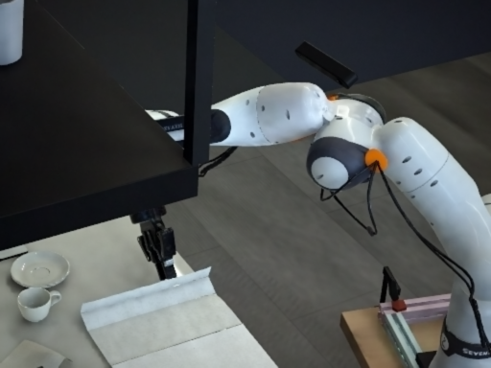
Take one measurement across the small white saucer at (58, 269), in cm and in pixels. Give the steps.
Real size ≈ 12.1 cm
Opposite edges: (10, 269), (70, 269)
Apparent size = 70 − 10 = 60 px
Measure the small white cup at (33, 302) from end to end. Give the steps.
Real size ≈ 7.0 cm
Opposite edges: (23, 316), (45, 289)
Apparent size = √((45 − 23)² + (316 − 289)²) = 35 px
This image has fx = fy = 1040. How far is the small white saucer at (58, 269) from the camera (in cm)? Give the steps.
Distance from the camera = focal length × real size / apparent size = 1040 × 12.1 / 60 = 209.7 cm
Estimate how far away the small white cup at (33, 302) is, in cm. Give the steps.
Distance from the camera = focal length × real size / apparent size = 1040 × 7.0 / 35 = 208.0 cm
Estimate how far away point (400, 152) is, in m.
1.80
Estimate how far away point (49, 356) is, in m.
1.92
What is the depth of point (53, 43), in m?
1.59
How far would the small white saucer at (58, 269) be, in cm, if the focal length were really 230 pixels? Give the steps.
Distance from the camera = focal length × real size / apparent size = 230 × 12.1 / 60 = 46.4 cm
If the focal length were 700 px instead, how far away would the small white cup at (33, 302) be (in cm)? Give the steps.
Distance from the camera = focal length × real size / apparent size = 700 × 7.0 / 35 = 140.0 cm
